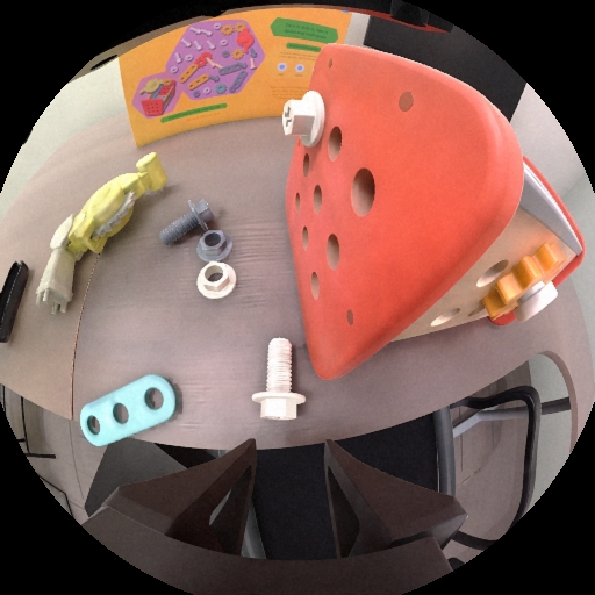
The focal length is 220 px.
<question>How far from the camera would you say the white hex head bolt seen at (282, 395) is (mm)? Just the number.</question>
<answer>110</answer>
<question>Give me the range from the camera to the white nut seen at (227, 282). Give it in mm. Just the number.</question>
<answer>161</answer>
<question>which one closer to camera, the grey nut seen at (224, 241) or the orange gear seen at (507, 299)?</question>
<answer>orange gear</answer>
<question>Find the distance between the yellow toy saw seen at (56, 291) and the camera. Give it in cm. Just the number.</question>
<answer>10.8</answer>
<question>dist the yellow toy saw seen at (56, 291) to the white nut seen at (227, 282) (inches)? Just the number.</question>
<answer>6.8</answer>
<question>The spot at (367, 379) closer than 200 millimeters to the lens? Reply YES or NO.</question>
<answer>YES</answer>
